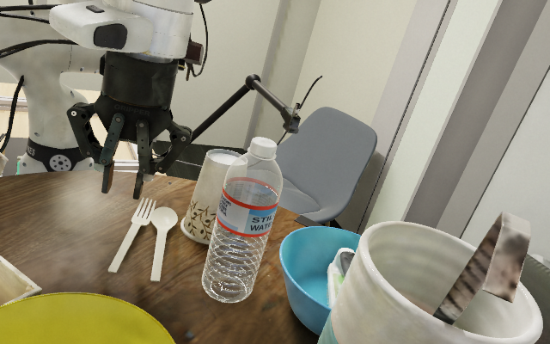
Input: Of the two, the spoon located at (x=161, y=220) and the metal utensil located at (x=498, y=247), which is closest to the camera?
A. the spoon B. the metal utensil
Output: B. the metal utensil
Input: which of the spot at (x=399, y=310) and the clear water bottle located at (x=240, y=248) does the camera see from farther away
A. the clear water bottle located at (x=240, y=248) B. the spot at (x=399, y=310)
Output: A. the clear water bottle located at (x=240, y=248)
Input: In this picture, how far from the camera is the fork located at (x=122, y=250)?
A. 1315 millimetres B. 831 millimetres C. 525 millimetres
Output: C. 525 millimetres
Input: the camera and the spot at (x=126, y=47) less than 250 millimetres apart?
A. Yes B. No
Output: B. No
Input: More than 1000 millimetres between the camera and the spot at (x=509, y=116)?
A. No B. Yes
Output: B. Yes
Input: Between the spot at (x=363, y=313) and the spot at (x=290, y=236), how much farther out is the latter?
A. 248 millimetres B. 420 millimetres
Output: A. 248 millimetres
